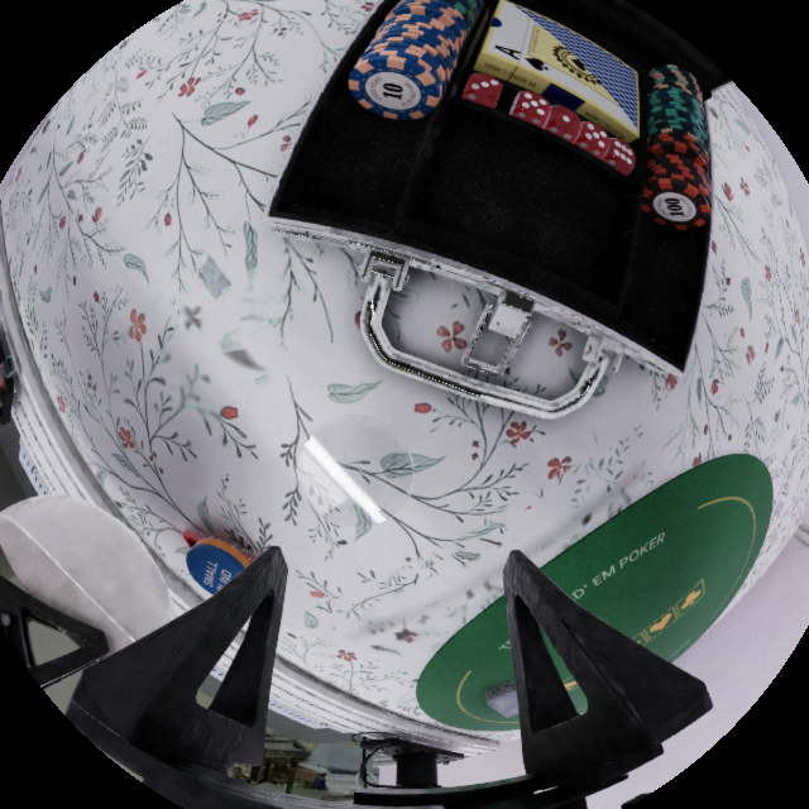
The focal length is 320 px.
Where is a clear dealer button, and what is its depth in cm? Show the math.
Pixel: (353, 482)
Endpoints: (314, 429), (398, 513)
Apparent size = sqrt((398 - 314)^2 + (513 - 429)^2) = 119 px
Actual size: about 5.6 cm
Depth = focal length * actual size / apparent size = 320 * 5.6 / 119 = 15.1 cm
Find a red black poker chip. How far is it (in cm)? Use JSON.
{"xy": [663, 206], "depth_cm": 10.1}
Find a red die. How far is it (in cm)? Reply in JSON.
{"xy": [564, 123], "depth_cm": 9.1}
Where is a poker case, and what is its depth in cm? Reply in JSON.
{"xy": [484, 170], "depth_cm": 11.1}
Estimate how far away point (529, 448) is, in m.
0.153
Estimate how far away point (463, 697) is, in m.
0.229
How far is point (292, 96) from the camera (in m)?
0.103
